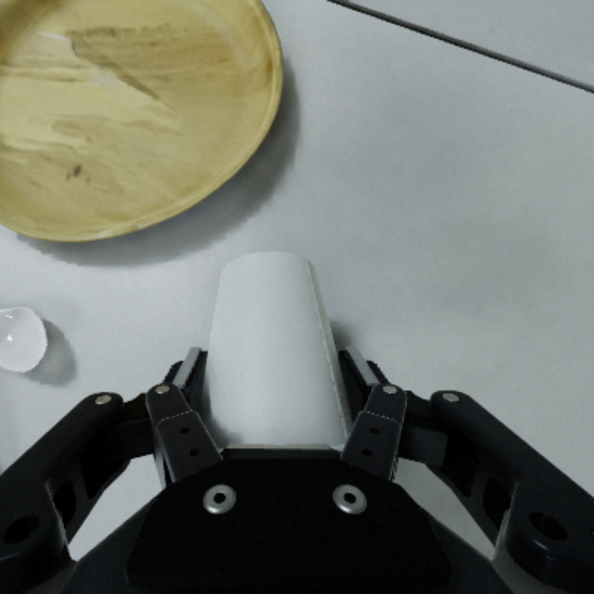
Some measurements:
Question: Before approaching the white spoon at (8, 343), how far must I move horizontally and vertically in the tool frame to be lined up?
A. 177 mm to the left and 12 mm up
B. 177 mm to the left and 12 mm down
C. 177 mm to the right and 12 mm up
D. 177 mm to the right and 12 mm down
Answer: B

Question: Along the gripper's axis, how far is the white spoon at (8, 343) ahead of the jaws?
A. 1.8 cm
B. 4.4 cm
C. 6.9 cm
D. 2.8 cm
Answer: B

